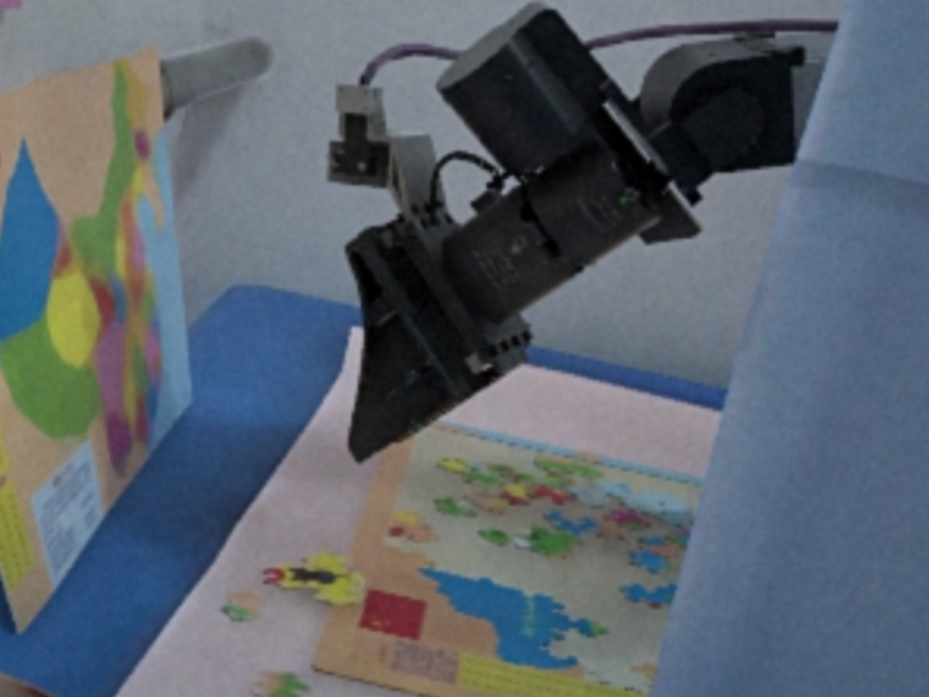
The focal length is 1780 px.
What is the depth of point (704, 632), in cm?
38.0
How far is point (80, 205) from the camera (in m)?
1.06
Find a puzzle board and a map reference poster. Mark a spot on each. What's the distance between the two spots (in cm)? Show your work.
Puzzle board: at (437, 620), depth ≈ 99.2 cm
Map reference poster: at (83, 306), depth ≈ 104.5 cm
Difference across the image ≈ 27.1 cm
Depth difference = 104.5 − 99.2 = 5.3 cm
Distance = √(difference across the image² + depth difference²) = √(27.1² + 5.3²) = 27.6 cm
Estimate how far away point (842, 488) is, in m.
0.37
